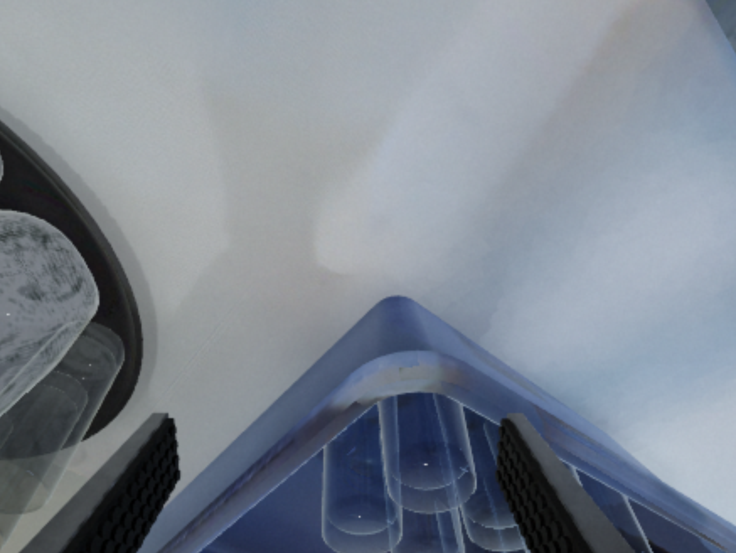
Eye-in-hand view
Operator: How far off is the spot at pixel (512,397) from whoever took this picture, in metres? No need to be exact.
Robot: ~0.22 metres
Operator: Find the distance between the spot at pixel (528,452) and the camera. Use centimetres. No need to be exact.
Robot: ~11 centimetres
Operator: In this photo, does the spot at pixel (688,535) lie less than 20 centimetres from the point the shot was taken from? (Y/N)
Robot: N
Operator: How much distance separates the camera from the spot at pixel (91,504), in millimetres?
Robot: ~92 millimetres
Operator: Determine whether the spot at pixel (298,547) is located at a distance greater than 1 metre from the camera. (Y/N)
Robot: N
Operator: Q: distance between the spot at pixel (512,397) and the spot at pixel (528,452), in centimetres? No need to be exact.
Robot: ~11 centimetres
